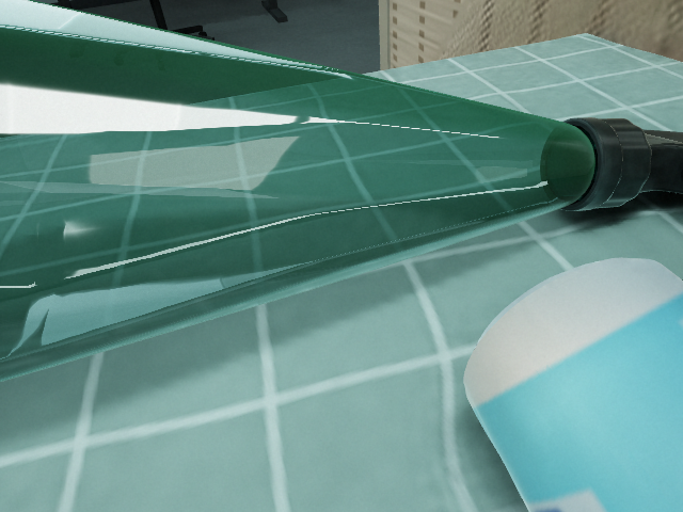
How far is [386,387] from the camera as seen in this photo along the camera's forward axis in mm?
118

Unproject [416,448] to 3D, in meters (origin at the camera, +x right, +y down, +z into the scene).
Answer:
(0.017, 0.043, 0.105)

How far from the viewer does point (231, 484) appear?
103 millimetres

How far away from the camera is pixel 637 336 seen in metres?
0.068

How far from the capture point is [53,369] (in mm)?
132

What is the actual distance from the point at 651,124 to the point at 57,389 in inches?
9.97

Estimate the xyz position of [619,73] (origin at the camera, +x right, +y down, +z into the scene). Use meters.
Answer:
(0.155, -0.102, 0.261)

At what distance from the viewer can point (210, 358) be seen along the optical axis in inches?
5.12

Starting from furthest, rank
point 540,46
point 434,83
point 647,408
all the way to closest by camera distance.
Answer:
point 540,46 → point 434,83 → point 647,408

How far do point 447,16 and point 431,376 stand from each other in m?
0.501

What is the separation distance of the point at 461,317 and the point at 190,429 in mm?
78

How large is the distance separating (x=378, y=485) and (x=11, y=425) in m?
0.094

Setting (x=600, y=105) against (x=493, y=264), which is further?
(x=600, y=105)

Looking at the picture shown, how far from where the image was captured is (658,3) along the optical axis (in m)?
0.288

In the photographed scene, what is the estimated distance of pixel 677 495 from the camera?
5.5 cm

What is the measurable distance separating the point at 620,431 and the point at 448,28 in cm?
54.0

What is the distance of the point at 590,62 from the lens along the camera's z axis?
0.277 metres

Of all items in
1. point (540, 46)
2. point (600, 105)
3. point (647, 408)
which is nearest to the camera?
point (647, 408)

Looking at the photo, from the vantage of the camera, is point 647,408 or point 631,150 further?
point 631,150

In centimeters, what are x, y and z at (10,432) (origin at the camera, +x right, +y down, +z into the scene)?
(-8.3, 4.4, 11.7)

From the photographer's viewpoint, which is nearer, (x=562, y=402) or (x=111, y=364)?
(x=562, y=402)

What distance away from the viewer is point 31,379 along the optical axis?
0.130 metres
